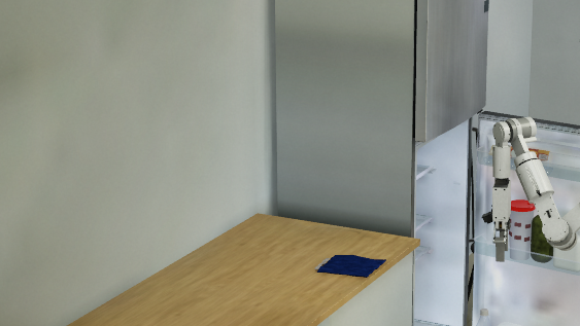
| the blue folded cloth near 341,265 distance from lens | 4.48 m. |
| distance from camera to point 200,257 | 4.59 m. |
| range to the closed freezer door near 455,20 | 4.77 m. |
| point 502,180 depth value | 3.85 m. |
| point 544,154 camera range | 5.02 m. |
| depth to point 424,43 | 4.62 m. |
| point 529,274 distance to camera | 5.21 m. |
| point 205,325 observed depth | 4.06 m. |
